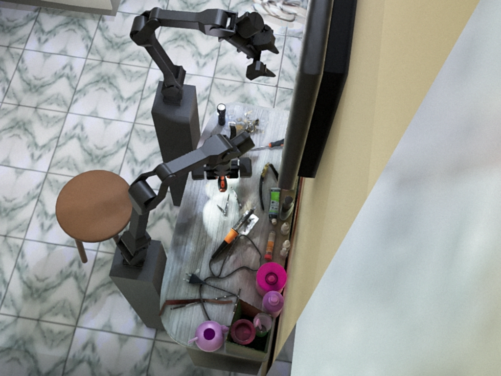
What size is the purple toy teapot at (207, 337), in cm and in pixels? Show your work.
Real size ≈ 8.9 cm
Edges: (202, 349), (215, 321)
Size in the image = √((215 - 202)² + (349 - 321)²) = 31 px
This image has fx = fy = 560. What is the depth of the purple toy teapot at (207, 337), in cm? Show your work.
Depth = focal length × real size / size in the image = 560 × 8.9 / 31 = 160.8 cm
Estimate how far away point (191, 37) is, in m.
3.288
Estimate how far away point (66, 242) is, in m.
2.742
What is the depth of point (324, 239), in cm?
84.5
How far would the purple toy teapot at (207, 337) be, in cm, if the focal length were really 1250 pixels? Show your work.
Depth = focal length × real size / size in the image = 1250 × 8.9 / 31 = 358.9 cm
